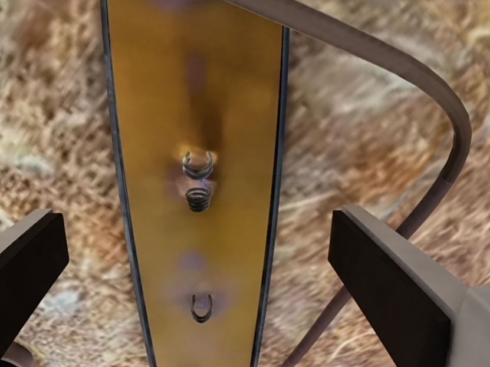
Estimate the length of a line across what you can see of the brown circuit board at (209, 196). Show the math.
True size ~ 4.0 cm
Endpoints: (128, 203), (271, 191)
Size in pixels = sqrt((271 - 128)**2 + (203 - 191)**2) = 144 px
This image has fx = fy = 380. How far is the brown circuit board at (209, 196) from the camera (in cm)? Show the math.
Distance from the camera = focal length * true size / size in pixels = 380 * 4.0 / 144 = 10.6 cm
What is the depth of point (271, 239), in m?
0.112
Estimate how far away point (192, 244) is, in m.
0.113
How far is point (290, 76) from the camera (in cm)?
9.3
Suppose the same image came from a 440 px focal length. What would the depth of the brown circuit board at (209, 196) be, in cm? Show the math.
Distance from the camera = focal length * true size / size in pixels = 440 * 4.0 / 144 = 12.2 cm
